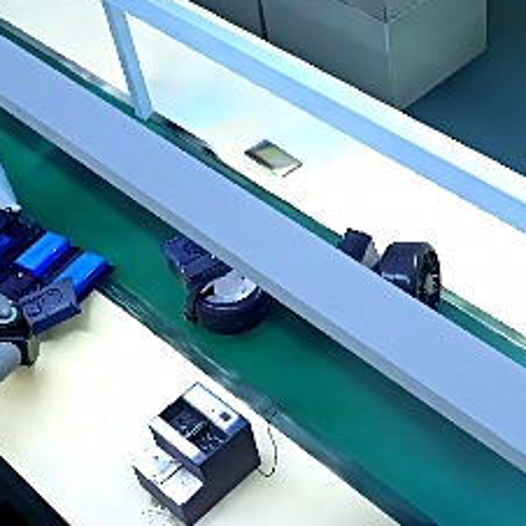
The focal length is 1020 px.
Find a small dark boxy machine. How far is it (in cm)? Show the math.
Pixel: (192, 478)
Edge pixels: (149, 493), (238, 412)
Span in the image = sqrt((238 - 149)**2 + (493 - 412)**2) = 120 px
Physical span ~ 20.4 cm
Depth = focal length * physical span / span in the image = 1020 * 20.4 / 120 = 173.4 cm
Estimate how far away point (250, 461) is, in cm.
169.7
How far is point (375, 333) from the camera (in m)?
0.917
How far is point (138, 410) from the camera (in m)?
1.822
